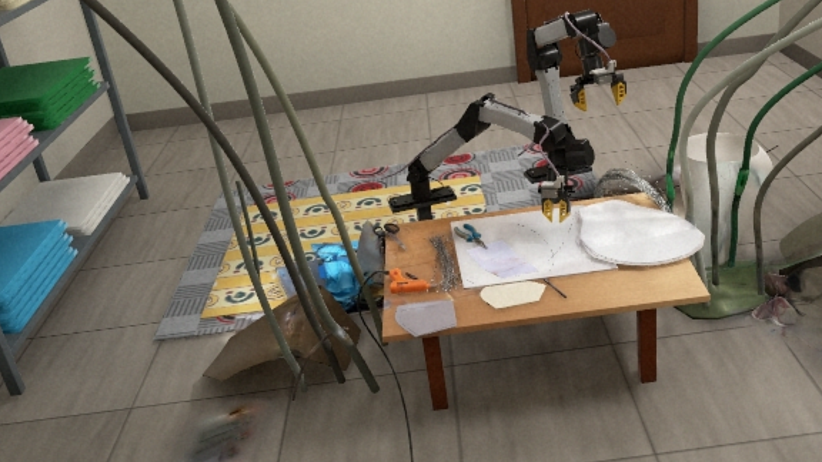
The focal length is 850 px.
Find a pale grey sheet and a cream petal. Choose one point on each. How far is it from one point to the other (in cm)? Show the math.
Pale grey sheet: pixel (414, 314), depth ≈ 209.5 cm
Cream petal: pixel (495, 301), depth ≈ 210.9 cm
Offset across the image ≈ 20.4 cm
Depth offset = 210.9 − 209.5 = 1.4 cm
Distance = √(offset across the image² + depth offset²) = √(20.4² + 1.4²) = 20.4 cm
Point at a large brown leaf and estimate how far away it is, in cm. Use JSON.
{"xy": [244, 350], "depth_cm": 245.7}
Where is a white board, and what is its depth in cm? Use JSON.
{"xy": [575, 263], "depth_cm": 223.3}
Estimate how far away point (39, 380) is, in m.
2.572
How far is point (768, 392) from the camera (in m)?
2.138
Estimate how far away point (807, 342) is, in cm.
230.0
